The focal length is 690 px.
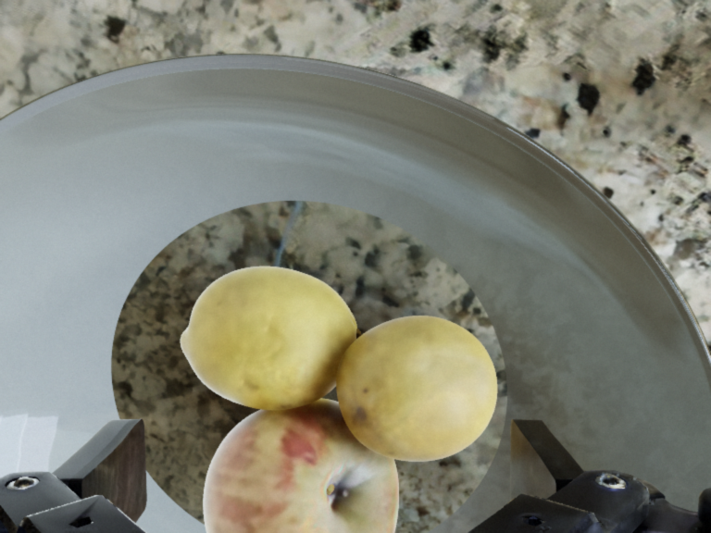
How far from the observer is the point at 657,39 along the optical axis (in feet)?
0.869

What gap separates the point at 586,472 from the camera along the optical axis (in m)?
0.119

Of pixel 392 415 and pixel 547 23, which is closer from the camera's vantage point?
pixel 392 415

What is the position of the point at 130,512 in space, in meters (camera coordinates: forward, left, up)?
(0.150, 0.049, -0.054)

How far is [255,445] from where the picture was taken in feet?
0.861

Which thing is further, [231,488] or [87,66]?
[87,66]

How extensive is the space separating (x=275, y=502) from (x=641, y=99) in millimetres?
210

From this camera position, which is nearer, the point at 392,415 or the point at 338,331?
the point at 392,415

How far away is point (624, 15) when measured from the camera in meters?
0.264

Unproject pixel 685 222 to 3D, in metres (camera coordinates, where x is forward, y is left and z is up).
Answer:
(0.285, -0.137, 0.018)

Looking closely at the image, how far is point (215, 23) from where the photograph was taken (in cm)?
28.1

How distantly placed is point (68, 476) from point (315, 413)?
15.1 centimetres

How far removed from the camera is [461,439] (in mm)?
254

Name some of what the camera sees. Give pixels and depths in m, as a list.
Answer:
- yellow lemon (417, 363): 0.245 m

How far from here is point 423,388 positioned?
243 millimetres

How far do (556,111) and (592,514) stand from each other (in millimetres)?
212

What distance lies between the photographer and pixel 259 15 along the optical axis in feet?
0.911

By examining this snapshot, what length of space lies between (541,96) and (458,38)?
0.041 m
